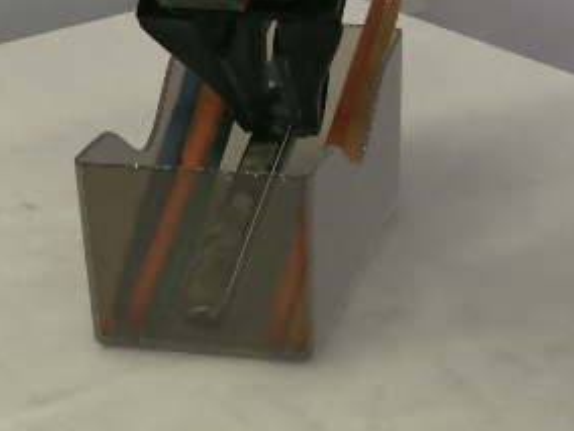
How far back from the lens is the dark knife seen at (178,126)?
approx. 911mm
Which is farther away in this picture, the point at (421,83) or the orange chopstick seen at (350,98)?
the point at (421,83)
How far into the scene is the point at (562,231), counting from the camera?
approx. 938mm
How much more distant than the point at (324,415) is the point at (500,59)?
approx. 313mm
What is the Euclidean distance between the dark knife seen at (178,126) and the orange chopstick seen at (350,98)?
approx. 62mm
Depth-wise, which is further back, the point at (67,19) or the point at (162,427)?
the point at (67,19)
